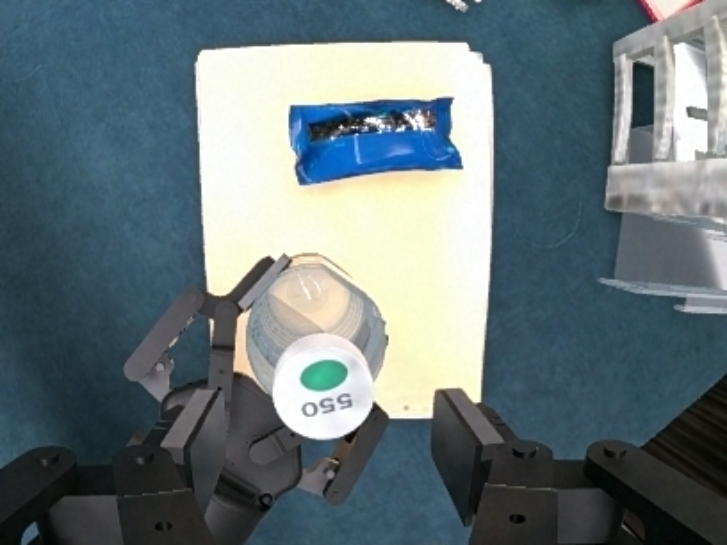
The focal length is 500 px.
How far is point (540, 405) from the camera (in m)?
0.38
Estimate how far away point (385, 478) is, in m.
0.37
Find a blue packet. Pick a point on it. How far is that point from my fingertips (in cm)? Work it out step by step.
Where the fingertips would meet: pixel (329, 427), depth ≈ 12.6 cm
Blue packet: pixel (330, 152), depth ≈ 35.3 cm
Ahead = object depth − fingertip depth = 35.3 − 12.6 = 22.7 cm
Right of the fingertips ≈ 0.7 cm
Down from the fingertips ≈ -9.8 cm
Total distance = √(ahead² + right² + down²) = √(22.7² + 0.7² + (-9.8)²) = 24.7 cm
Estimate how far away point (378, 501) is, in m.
0.37
